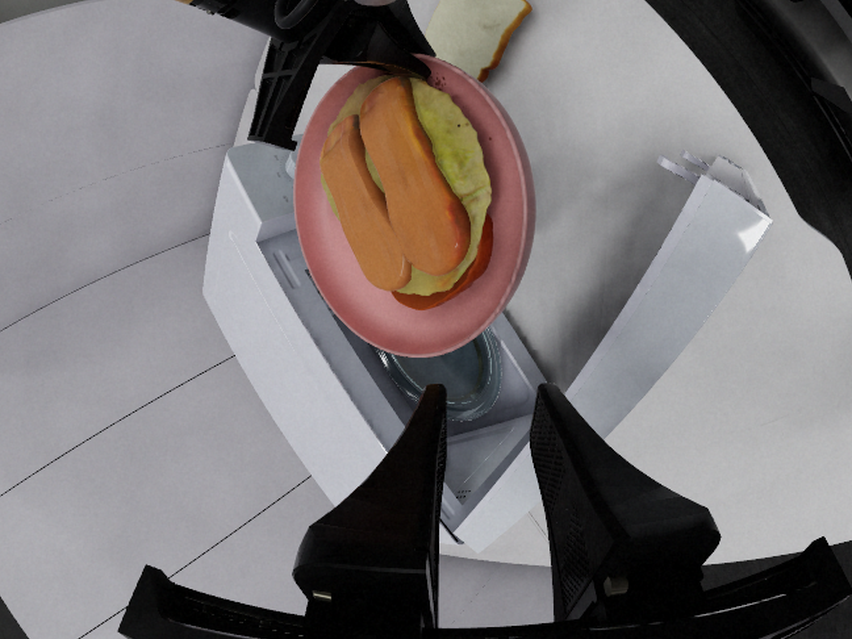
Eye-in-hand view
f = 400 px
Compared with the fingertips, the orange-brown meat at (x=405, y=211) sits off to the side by 4.1 cm to the left.
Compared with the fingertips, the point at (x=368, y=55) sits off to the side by 5.4 cm to the left.
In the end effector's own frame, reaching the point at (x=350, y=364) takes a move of 10.6 cm to the left, 12.0 cm down and 19.7 cm forward.
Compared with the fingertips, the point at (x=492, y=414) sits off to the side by 4.4 cm to the right.
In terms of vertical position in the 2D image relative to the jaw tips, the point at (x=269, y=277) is further up.
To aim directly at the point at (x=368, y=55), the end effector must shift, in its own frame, up.
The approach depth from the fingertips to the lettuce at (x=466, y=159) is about 13.8 cm.
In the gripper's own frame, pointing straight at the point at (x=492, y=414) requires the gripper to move down.
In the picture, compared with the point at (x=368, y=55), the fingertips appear lower.
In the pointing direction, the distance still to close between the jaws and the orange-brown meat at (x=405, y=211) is 14.5 cm.
